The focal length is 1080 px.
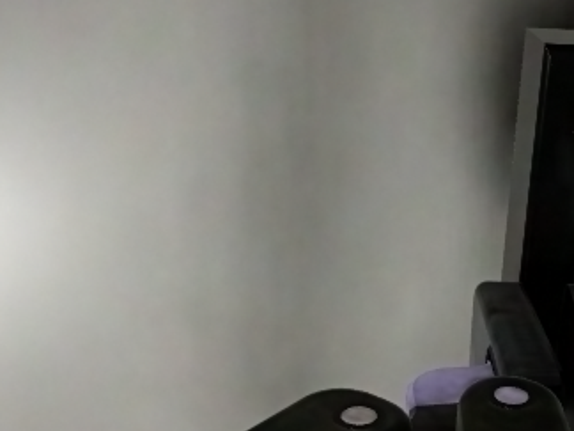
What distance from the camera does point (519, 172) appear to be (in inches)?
6.65

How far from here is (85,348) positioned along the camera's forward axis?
0.204 meters

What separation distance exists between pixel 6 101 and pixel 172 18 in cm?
3.2

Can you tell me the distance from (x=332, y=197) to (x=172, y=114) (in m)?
0.031

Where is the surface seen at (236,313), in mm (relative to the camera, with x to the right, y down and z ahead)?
(-9, 18, 201)

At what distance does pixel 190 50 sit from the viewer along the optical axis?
0.186m

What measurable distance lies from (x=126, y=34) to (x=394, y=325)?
0.071 metres

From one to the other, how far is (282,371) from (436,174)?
4.8 centimetres

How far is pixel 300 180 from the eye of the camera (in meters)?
0.192

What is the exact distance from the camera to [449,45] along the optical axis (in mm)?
184

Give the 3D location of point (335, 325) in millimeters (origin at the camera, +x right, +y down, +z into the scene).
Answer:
(9, 20, 201)

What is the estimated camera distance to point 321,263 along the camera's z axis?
0.647 ft

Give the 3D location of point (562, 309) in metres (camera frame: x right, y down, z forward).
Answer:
(0.043, 0.015, 0.166)

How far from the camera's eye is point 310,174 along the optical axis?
0.629 ft

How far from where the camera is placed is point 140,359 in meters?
0.205

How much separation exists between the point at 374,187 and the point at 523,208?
0.034m

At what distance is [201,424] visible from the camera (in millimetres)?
209
